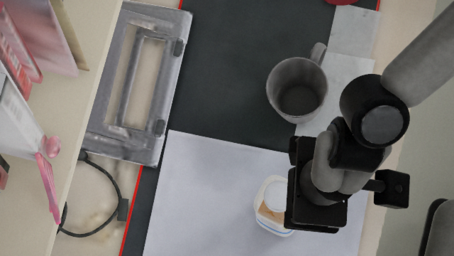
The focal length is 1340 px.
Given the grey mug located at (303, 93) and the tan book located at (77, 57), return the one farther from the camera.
grey mug
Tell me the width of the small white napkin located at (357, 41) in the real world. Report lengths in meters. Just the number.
0.06
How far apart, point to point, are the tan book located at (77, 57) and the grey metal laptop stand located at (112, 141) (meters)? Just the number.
0.53
